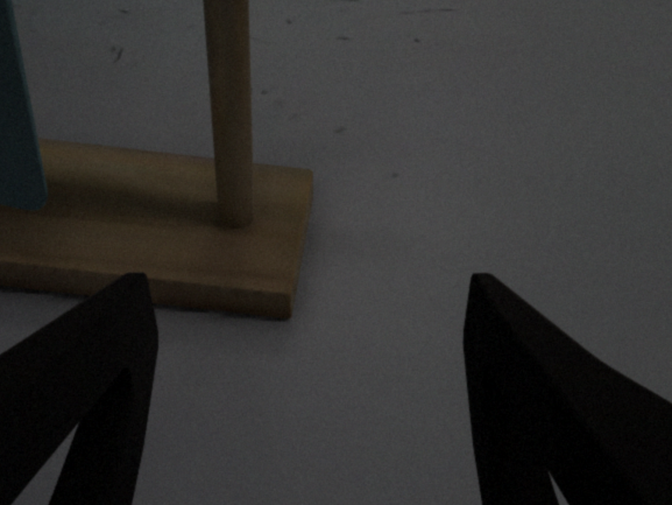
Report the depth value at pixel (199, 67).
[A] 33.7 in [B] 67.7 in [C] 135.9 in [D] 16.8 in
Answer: D
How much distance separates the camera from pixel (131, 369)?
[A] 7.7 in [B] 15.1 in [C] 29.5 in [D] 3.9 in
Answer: D
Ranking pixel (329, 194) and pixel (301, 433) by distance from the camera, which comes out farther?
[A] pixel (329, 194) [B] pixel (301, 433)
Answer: A
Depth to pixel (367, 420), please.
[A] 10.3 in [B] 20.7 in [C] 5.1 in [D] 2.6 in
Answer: A
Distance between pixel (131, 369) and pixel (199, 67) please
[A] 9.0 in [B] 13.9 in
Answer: B
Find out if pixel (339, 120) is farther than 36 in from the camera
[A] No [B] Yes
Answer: A
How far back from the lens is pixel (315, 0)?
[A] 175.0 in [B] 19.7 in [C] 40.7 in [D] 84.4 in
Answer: B
